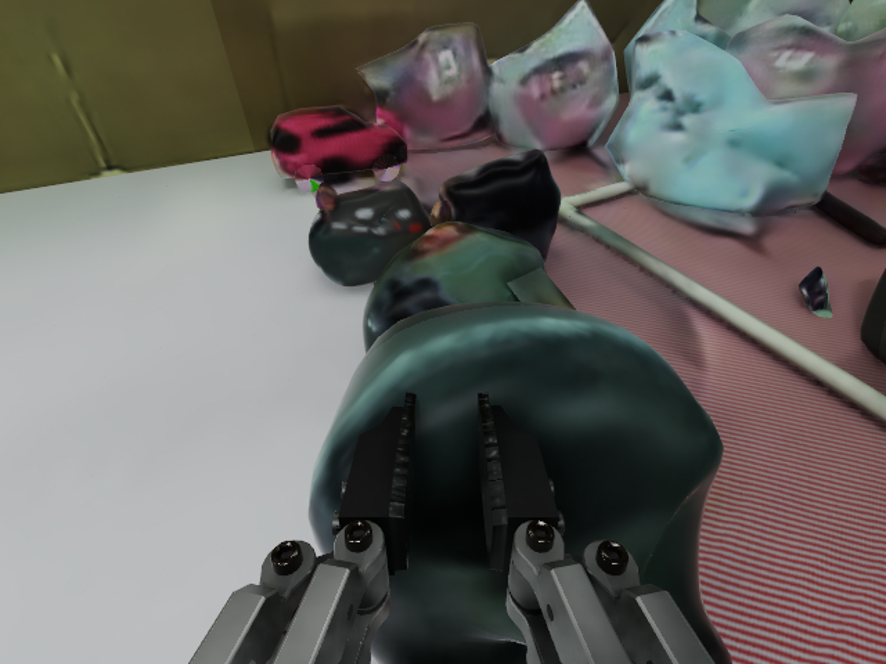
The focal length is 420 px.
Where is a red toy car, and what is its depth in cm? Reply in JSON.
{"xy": [332, 137], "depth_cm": 74.4}
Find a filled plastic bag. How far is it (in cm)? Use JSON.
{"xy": [427, 103], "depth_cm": 86.8}
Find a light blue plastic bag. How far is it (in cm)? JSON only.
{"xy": [681, 119], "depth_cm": 69.3}
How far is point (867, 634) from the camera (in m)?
0.282
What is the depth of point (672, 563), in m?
0.151
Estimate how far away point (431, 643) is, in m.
0.153
